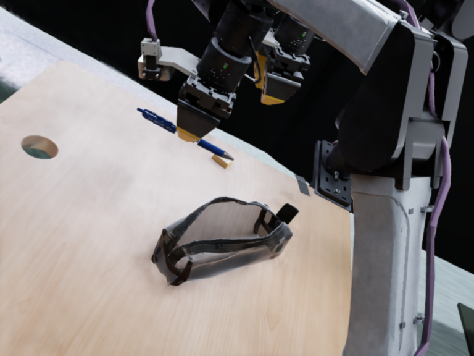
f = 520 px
To fit around the black mesh pencil case, the fingers should spread 9.9 cm.
From the lens, the blue pen @ (163,122) is about 71.1 cm away.
